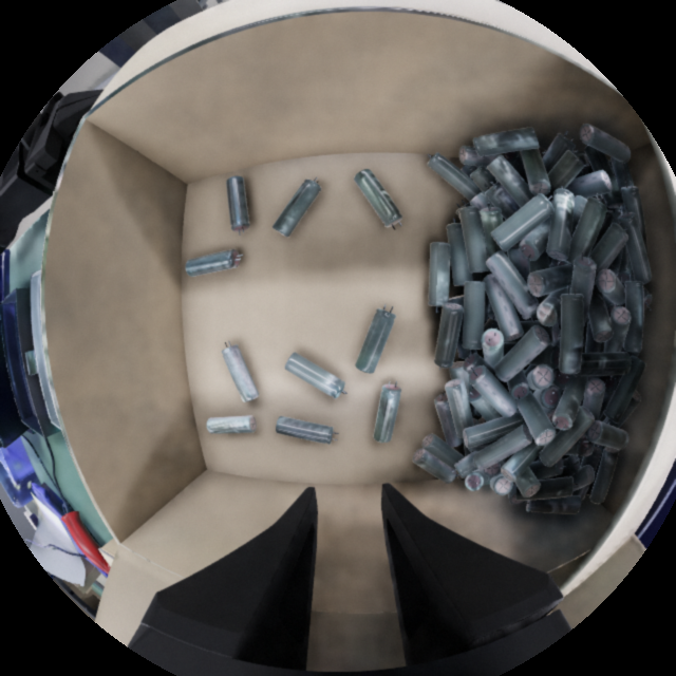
Question: For this image, determine the depth of the surface at (547,139). In centimetres, please. Format: JSON
Answer: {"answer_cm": 9.0}

Question: Compared with the surface at (370,359), is the surface at (225,390) closer to the camera? Format: JSON
Answer: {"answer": false}

Question: Determine whether the capacitor near (389,411) is positioned at a distance of less than 30 cm from the camera. Format: JSON
Answer: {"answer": true}

